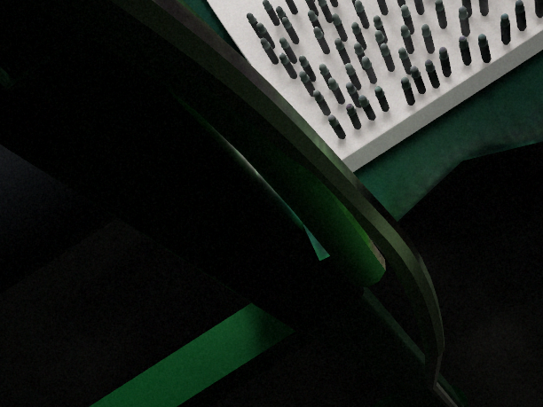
**Question:** How far does the camera sit from point 35,298?
A: 73 centimeters
B: 123 centimeters
**Answer:** B

**Question:** How far does the camera sit from point 64,139?
A: 5 centimeters
B: 9 centimeters
C: 17 centimeters
**Answer:** C

**Question:** How far does the camera sit from point 413,338?
A: 43 centimeters
B: 205 centimeters
C: 94 centimeters
**Answer:** C

**Question:** How far does the camera sit from point 515,347?
A: 130 centimeters
B: 88 centimeters
C: 193 centimeters
D: 287 centimeters
**Answer:** B

**Question:** How far does the camera sit from point 192,153?
A: 19 centimeters
B: 29 centimeters
**Answer:** A

**Question:** How far does the camera sit from point 237,124?
A: 6 centimeters
B: 17 centimeters
C: 10 centimeters
**Answer:** B

**Question:** How far away from the viewer does point 132,285 sit?
A: 116 centimeters
B: 83 centimeters
**Answer:** A

